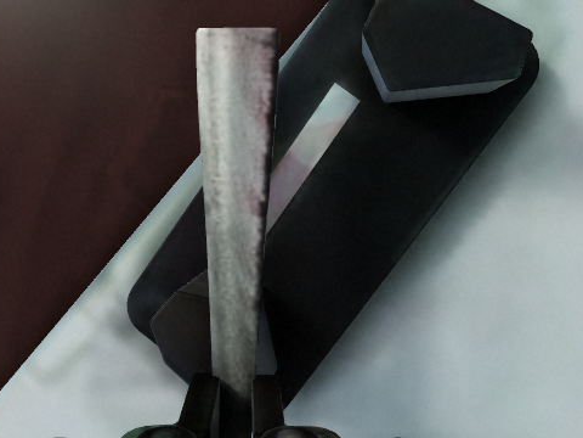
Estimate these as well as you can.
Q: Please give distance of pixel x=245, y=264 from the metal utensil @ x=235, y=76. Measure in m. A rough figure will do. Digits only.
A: 0.05
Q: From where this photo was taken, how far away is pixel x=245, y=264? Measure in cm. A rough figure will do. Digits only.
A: 16
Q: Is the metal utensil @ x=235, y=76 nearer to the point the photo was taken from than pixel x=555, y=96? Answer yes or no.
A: Yes.
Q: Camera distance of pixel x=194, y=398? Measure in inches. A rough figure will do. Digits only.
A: 6
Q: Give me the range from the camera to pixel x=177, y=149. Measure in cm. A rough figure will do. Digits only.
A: 23
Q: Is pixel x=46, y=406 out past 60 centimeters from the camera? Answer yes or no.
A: No.
